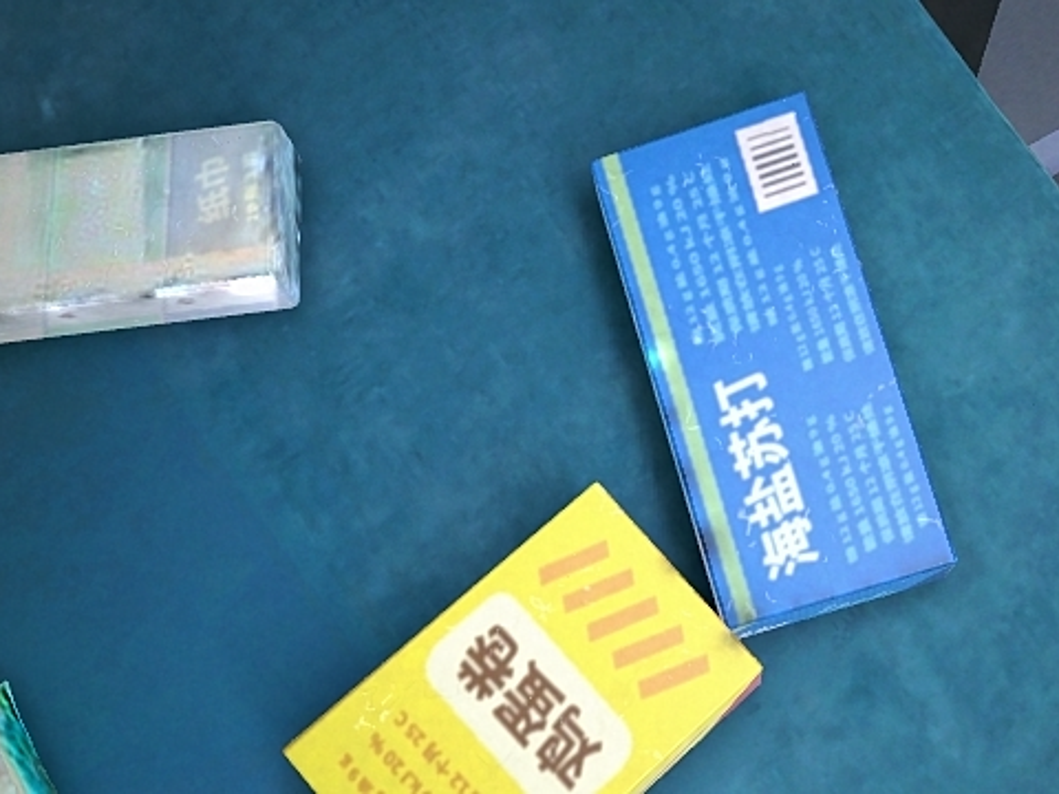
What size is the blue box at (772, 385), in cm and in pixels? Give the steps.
Actual size ≈ 22.3 cm
Edges: (689, 127), (844, 606)
Size in the image = √((844 − 689)² + (606 − 127)²) = 503 px
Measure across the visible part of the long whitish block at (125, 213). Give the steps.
Actual size ≈ 8.5 cm
Edges: (116, 139), (139, 326)
Size in the image = √((139 − 116)² + (326 − 139)²) = 188 px
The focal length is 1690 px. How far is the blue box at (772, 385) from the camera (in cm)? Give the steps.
Depth = focal length × actual size / size in the image = 1690 × 22.3 / 503 = 74.9 cm
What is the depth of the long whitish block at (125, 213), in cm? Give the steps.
Depth = focal length × actual size / size in the image = 1690 × 8.5 / 188 = 76.4 cm
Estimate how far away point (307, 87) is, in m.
0.814
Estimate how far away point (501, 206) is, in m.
0.794
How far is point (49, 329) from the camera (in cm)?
77.1
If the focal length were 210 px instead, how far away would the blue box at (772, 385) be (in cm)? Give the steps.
Depth = focal length × actual size / size in the image = 210 × 22.3 / 503 = 9.3 cm
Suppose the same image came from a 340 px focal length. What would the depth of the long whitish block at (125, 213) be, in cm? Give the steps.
Depth = focal length × actual size / size in the image = 340 × 8.5 / 188 = 15.4 cm
